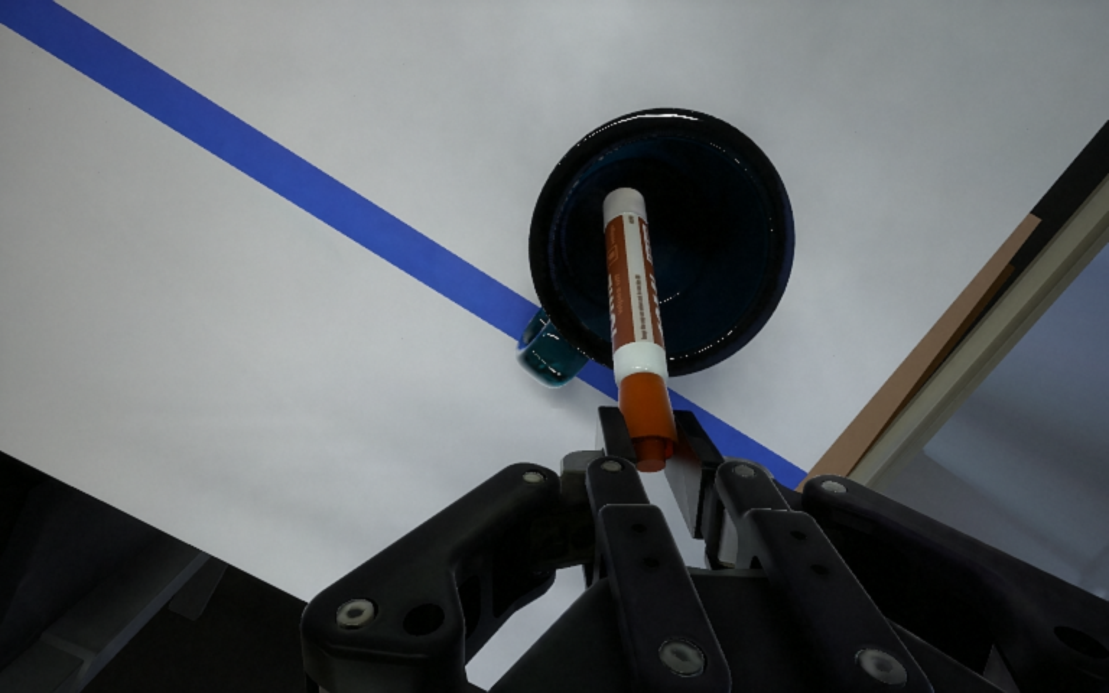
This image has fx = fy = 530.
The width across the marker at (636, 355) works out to 0.017 m.
